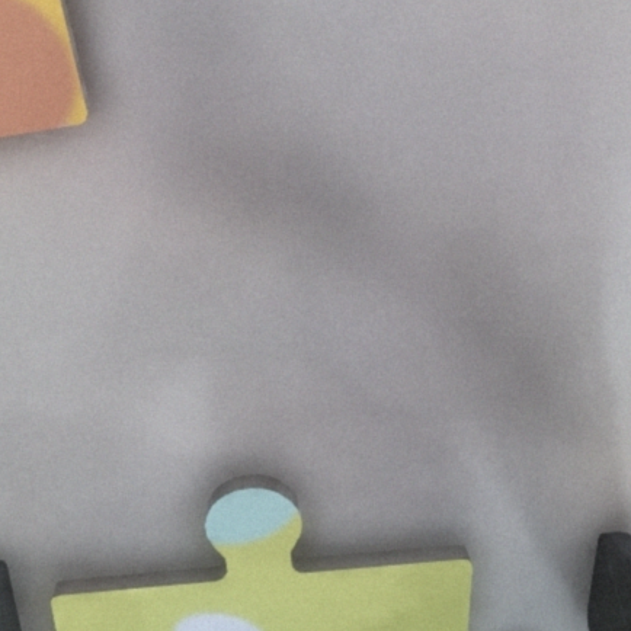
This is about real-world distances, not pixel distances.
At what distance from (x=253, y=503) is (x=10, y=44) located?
0.170ft

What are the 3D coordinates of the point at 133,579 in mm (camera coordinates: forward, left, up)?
(107, 20, -29)

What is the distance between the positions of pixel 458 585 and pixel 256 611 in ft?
0.074

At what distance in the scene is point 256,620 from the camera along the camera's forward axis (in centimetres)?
10.9

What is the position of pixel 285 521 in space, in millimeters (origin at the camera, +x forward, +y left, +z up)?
(102, 3, -22)

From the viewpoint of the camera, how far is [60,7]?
2.91 inches

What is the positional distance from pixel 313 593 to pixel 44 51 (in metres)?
0.065

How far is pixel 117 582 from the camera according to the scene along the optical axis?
10.6cm

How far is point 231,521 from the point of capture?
0.332ft

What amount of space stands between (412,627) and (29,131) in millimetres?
69

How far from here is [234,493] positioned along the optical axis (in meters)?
0.099

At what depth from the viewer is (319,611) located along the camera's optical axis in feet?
0.356

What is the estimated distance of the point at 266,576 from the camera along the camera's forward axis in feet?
0.346

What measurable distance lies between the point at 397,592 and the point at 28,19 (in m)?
0.071

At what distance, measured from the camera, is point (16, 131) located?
0.257 feet

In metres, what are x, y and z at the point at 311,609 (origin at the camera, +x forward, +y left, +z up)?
(0.108, 0.000, -0.033)

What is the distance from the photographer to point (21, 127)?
7.8 centimetres
